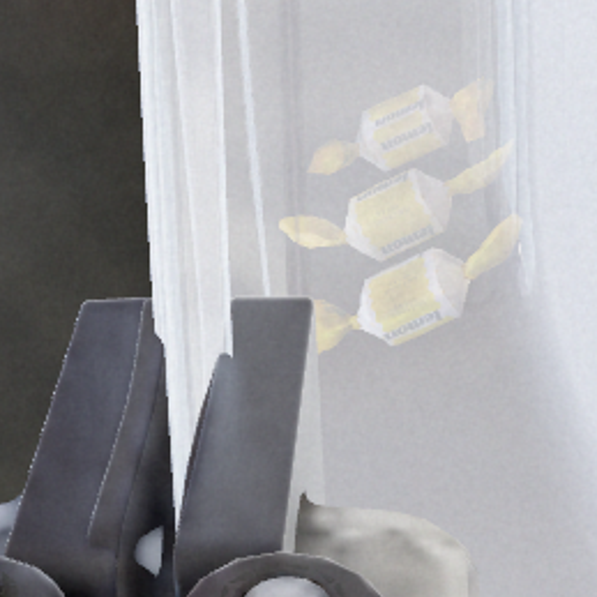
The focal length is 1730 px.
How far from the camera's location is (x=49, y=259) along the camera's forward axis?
485mm

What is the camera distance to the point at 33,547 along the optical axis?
0.354ft

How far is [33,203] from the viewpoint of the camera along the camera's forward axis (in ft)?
1.671

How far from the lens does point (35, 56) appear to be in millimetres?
568

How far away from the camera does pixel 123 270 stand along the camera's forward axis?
18.22 inches
